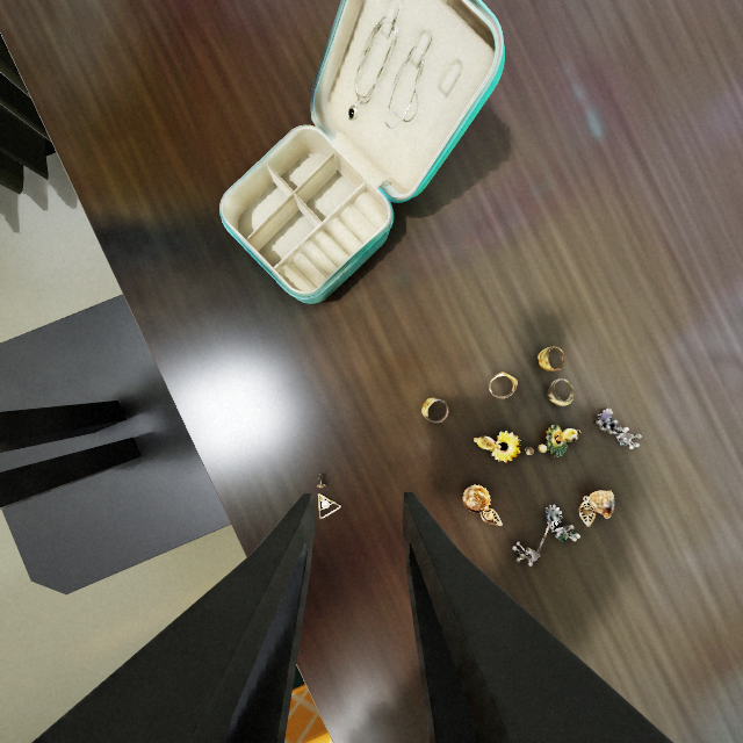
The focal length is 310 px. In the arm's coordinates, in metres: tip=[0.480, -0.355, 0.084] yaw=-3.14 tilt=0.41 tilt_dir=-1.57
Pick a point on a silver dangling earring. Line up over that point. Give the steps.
Silver dangling earring: at (605, 417)
Going straight down, the gripper lands at: (361, 431)
Gap right in the image ~ 0.189 m
Gap up in the image ~ 0.011 m
Image right, in the arm's axes = (cos(yaw), sin(yaw)) = (cos(-3.14), sin(-3.14)) = (-1.000, -0.002)
Image up, in the arm's axes = (-sin(yaw), cos(yaw)) = (0.002, -1.000)
Move = gap right * image right + gap up * image up = 0.189 * (-1.000, -0.002) + 0.011 * (0.002, -1.000) = (-0.189, -0.011) m
Goal = tip + move = (0.480, -0.355) + (-0.189, -0.011) = (0.291, -0.366) m
Distance to move = sqrt((-0.189)**2 + (-0.011)**2) = 0.189 m
Already lined up (within 0.02 m)? 0.189 >= 0.02, so no
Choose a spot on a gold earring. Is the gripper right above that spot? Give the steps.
Gold earring: at (475, 498)
Going straight down, the gripper lands at: (361, 431)
Gap right in the image ~ 0.089 m
Gap up in the image ~ -0.053 m
Image right, in the arm's axes = (cos(yaw), sin(yaw)) = (cos(-3.14), sin(-3.14)) = (-1.000, -0.002)
Image up, in the arm's axes = (-sin(yaw), cos(yaw)) = (0.002, -1.000)
Move = gap right * image right + gap up * image up = 0.089 * (-1.000, -0.002) + (-0.053) * (0.002, -1.000) = (-0.089, 0.053) m
Goal = tip + move = (0.480, -0.355) + (-0.089, 0.053) = (0.391, -0.302) m
Distance to move = sqrt((-0.089)**2 + 0.053**2) = 0.104 m
Lined up (within 0.02 m)? 0.104 >= 0.02, so no
